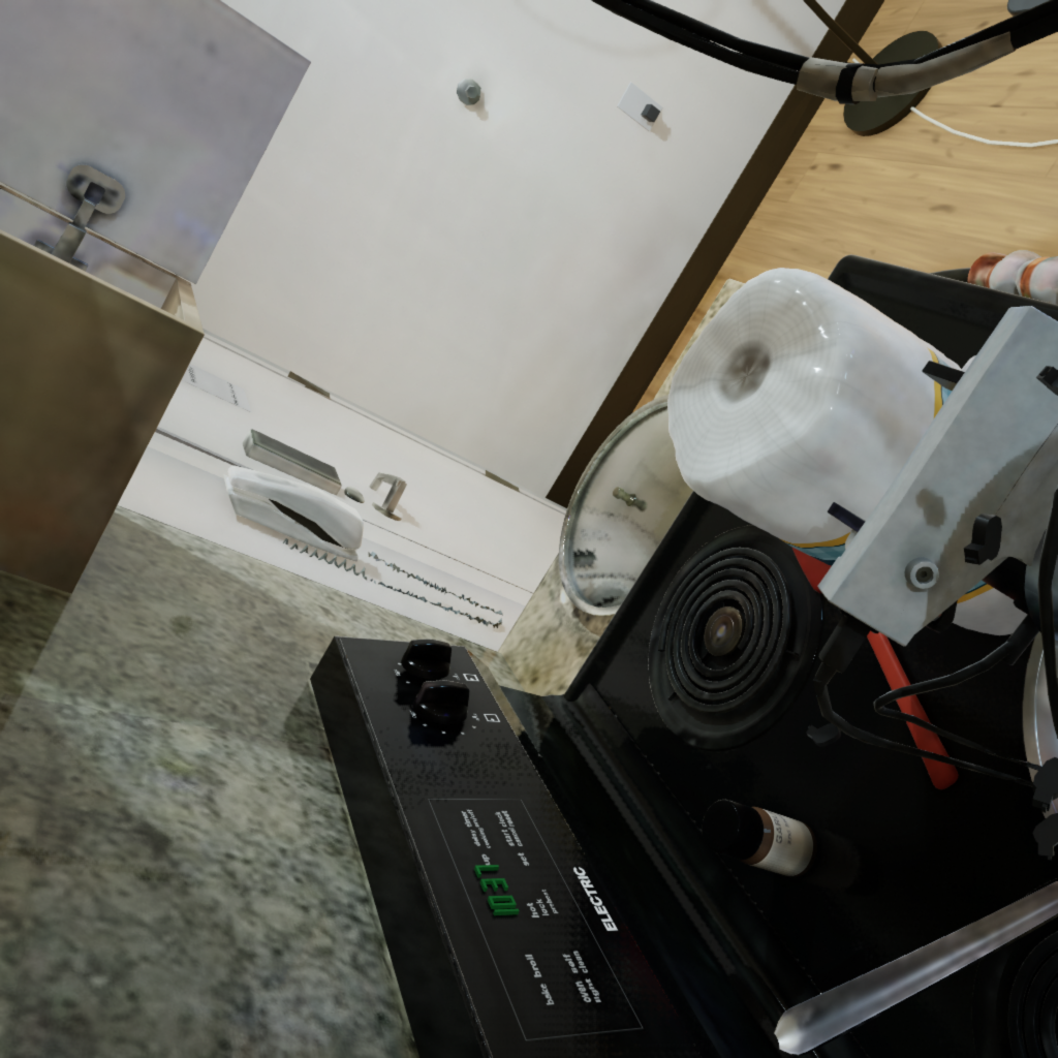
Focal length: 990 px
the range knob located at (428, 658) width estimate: 2 in
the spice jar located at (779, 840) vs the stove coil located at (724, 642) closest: the spice jar
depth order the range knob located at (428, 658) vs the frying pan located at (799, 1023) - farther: the range knob
